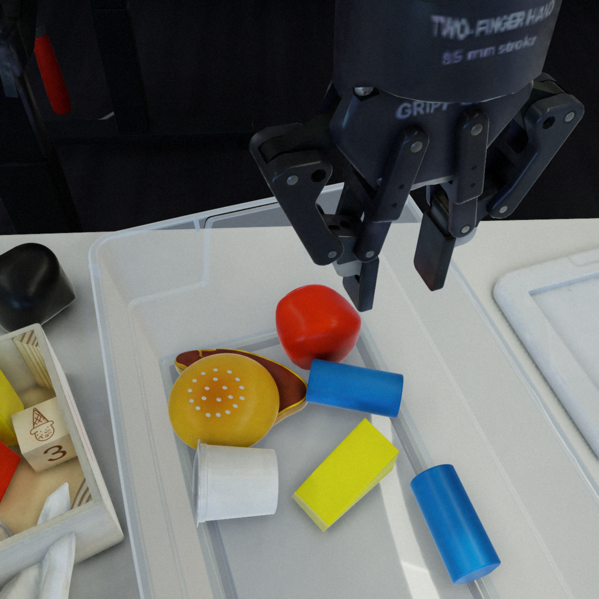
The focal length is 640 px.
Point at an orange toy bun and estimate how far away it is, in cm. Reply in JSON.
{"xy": [211, 414], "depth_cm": 39.8}
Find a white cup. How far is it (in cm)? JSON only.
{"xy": [222, 481], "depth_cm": 35.9}
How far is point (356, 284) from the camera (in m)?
0.304
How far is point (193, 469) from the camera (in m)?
0.372
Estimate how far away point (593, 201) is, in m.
1.678
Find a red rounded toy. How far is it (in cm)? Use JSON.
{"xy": [306, 334], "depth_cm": 42.0}
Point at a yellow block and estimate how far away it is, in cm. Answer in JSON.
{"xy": [375, 460], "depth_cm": 39.1}
